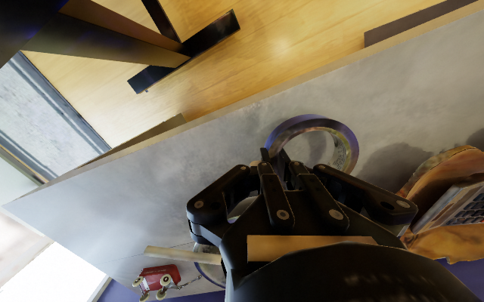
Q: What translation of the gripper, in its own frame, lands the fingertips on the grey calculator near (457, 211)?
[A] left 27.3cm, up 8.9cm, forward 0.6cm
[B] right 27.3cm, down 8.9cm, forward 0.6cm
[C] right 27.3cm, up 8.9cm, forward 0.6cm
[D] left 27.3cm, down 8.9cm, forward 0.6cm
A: B
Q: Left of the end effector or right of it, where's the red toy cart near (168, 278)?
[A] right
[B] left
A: B
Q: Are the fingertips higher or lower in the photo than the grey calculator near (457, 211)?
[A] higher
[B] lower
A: A
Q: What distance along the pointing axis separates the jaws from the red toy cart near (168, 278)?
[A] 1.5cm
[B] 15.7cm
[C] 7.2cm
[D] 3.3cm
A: D
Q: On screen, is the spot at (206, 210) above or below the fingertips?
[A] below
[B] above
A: A
